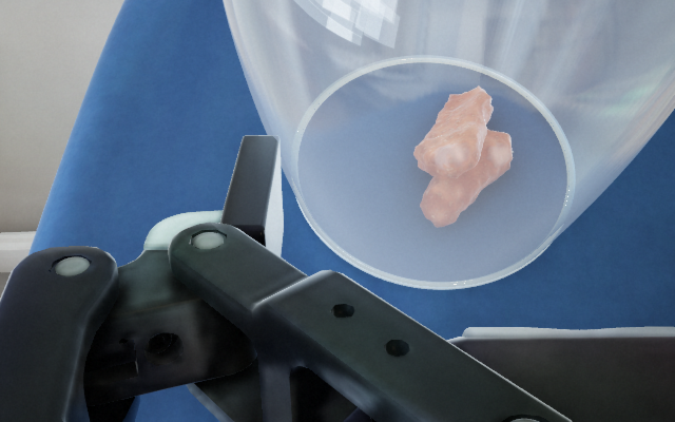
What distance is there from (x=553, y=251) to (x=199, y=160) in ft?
0.29

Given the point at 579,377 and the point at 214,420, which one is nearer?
the point at 579,377

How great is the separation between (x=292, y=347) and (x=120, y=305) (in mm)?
30

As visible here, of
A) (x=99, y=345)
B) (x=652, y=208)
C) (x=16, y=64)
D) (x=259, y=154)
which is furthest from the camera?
(x=16, y=64)

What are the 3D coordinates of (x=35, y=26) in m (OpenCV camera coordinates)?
(-0.311, -0.189, 0.832)

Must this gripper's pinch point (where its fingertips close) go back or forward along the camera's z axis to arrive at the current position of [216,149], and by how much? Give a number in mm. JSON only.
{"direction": "forward", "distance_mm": 32}

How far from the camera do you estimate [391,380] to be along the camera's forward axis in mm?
85

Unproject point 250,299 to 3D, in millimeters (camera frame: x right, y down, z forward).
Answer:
(-11, 11, 104)

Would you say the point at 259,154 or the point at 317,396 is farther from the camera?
the point at 259,154

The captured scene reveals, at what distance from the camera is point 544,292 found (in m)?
0.18

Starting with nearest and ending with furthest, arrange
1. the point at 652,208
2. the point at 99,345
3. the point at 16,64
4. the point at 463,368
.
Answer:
the point at 463,368 → the point at 99,345 → the point at 652,208 → the point at 16,64

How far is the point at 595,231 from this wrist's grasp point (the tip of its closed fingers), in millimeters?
39

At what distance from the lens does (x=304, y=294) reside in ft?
0.32

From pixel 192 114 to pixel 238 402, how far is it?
108 millimetres

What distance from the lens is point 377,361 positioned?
8.7 centimetres

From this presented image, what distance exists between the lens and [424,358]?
0.288 ft

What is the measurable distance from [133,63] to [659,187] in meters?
0.14

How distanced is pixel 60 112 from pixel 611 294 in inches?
34.05

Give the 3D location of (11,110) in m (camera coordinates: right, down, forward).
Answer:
(-0.380, -0.117, 0.941)

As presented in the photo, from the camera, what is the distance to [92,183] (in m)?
0.20

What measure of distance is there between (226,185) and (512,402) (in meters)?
0.13

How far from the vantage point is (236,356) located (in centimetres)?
12.1

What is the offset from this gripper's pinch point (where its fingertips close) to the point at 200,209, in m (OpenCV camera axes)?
(-0.065, 0.012, 0.022)

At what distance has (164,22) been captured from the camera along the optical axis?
0.23 meters

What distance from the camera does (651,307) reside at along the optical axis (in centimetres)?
18.1

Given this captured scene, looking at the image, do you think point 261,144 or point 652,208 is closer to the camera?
point 261,144

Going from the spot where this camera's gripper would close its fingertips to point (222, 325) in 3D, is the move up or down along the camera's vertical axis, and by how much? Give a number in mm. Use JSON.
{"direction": "down", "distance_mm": 29}
